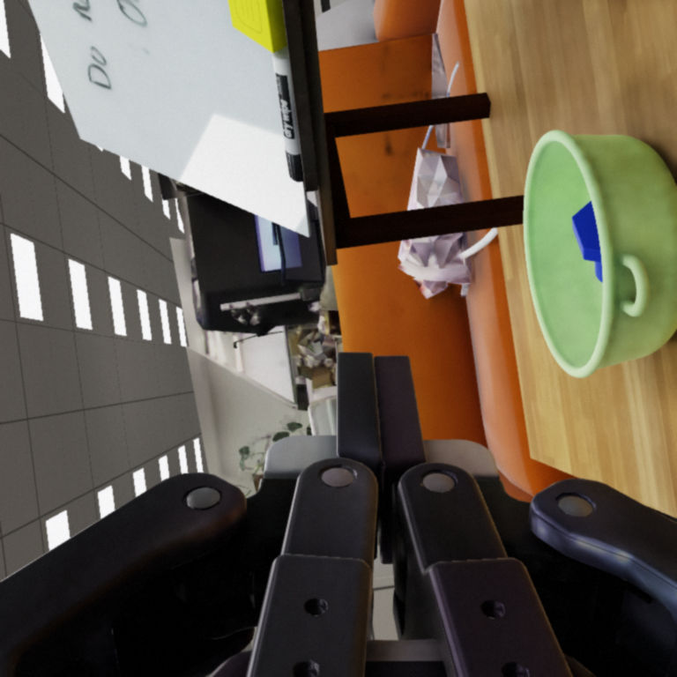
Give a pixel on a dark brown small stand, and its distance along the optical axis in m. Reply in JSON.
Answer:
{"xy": [426, 224], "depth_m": 0.739}

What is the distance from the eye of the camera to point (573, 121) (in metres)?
0.608

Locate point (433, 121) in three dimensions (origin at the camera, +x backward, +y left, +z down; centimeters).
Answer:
(-85.1, -10.0, -23.0)

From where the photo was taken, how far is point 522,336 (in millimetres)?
845

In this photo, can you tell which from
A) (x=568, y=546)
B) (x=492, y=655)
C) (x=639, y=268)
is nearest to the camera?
(x=492, y=655)

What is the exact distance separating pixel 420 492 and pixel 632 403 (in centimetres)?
49.3

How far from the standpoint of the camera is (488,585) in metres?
0.093

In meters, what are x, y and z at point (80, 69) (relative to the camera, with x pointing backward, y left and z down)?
(-0.771, 0.248, -0.259)

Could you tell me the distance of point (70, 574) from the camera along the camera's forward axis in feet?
0.325

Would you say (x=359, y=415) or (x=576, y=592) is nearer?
(x=576, y=592)

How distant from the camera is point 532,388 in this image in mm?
831

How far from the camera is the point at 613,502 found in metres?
0.113

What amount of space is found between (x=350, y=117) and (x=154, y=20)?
0.245 metres

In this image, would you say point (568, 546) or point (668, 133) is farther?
point (668, 133)

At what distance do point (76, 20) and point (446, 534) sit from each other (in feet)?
2.402

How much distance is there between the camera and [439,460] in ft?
0.430

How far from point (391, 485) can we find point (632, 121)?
1.460 ft

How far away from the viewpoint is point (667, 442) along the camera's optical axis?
0.517 m
